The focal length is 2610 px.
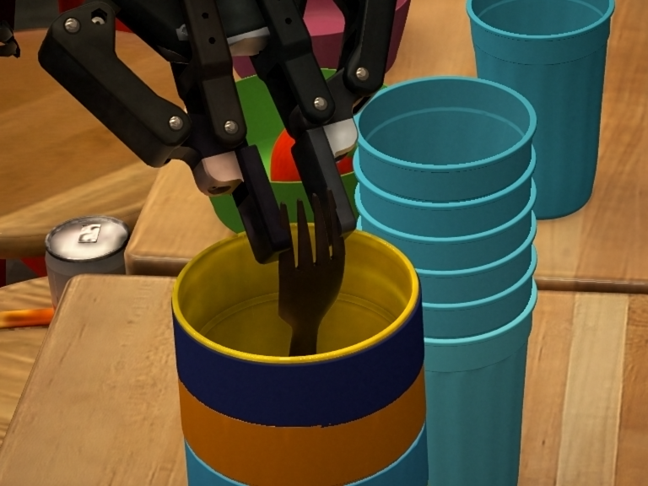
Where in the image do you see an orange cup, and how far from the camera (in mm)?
[236,445], 902 mm

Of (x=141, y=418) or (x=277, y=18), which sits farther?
(x=141, y=418)

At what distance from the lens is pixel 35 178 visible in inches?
78.95

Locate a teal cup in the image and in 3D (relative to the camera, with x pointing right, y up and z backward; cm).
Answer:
[461, 254], at (5.6, -0.5, -106.3)

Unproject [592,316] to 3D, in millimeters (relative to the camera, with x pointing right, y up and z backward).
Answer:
(134, -37, -1300)

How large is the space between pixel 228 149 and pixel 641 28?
706 millimetres

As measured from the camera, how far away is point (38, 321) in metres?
1.85

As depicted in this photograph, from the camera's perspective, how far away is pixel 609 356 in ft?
4.17

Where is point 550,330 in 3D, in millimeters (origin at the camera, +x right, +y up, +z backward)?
(112, -43, -1291)

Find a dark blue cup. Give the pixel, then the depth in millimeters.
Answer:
(330, 386), 884 millimeters

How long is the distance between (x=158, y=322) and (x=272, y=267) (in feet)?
1.20

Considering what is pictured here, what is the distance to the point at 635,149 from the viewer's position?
1.43 meters

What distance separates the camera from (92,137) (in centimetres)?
205.4

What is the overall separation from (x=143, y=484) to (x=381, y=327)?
28.6 centimetres

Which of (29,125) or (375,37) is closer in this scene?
(375,37)

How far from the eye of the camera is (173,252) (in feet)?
4.49

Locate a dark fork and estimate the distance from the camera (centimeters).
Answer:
[310,291], 89.9 centimeters

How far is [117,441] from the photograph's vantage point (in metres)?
1.23

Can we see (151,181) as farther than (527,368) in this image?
Yes

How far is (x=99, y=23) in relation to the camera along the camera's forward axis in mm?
882
